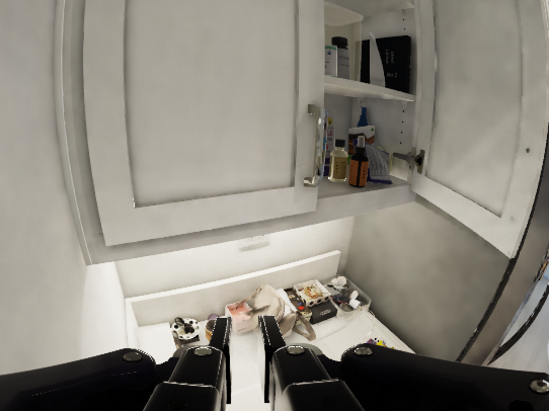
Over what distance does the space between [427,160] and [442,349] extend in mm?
598

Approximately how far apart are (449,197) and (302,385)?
0.66m

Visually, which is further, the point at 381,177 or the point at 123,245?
the point at 381,177

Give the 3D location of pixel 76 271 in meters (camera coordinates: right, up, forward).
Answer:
(-0.279, -0.095, 0.302)

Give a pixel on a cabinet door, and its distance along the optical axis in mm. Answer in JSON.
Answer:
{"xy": [252, 62], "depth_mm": 379}

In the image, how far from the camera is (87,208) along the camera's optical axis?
0.34 meters

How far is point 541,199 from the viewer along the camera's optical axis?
0.41 metres

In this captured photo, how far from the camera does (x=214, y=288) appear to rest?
2.806ft

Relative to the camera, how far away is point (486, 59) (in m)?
0.38

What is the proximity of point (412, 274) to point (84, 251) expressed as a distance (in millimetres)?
895

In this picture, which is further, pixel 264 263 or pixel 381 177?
pixel 264 263

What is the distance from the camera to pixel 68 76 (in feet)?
0.87

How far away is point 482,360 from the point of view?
0.54m

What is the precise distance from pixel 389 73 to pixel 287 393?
853mm

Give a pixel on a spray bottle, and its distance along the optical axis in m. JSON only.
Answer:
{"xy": [358, 168], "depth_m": 0.622}

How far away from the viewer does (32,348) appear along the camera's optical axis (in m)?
0.13

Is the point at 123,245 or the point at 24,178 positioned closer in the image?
the point at 24,178

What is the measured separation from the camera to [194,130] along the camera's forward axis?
1.227 feet

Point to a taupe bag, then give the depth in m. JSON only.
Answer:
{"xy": [269, 301], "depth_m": 0.810}

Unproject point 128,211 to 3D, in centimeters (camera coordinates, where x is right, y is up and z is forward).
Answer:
(-21.4, -0.8, 35.6)
